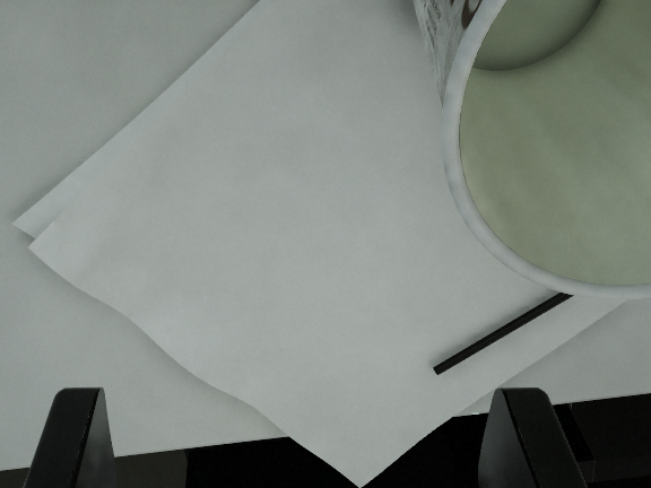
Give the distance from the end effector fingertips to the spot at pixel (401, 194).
roughly 171 mm
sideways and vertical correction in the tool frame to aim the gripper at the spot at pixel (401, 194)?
44 mm to the right; 46 mm down
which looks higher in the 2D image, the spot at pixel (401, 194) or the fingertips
the spot at pixel (401, 194)
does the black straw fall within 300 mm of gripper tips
yes
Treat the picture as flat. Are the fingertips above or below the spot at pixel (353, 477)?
above
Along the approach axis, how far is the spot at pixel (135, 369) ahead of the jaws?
roughly 158 mm
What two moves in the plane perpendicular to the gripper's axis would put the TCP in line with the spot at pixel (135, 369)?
60 mm to the left; 129 mm down
